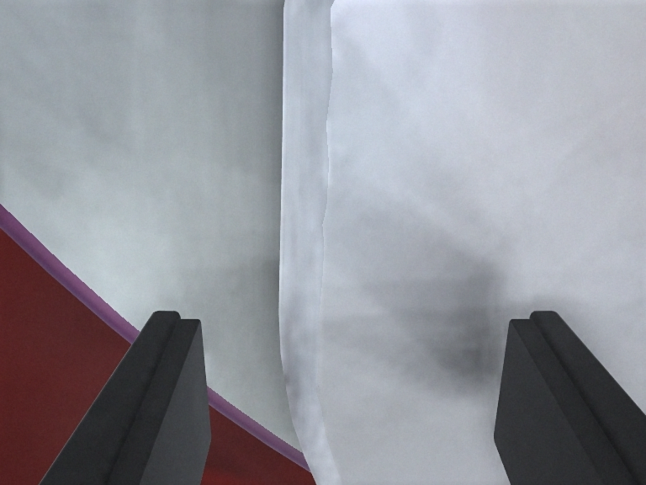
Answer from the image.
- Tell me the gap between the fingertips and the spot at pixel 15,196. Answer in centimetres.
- About 6.7 cm from the spot at pixel 15,196.
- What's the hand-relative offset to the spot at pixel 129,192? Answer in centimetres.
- 4.0 cm to the left, 2.1 cm up and 2.7 cm forward in the gripper frame.
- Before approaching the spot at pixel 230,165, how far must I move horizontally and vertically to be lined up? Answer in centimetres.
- Go 2.1 cm to the left and 2.6 cm up.
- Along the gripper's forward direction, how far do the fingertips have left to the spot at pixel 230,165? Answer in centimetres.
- Approx. 3.0 cm.
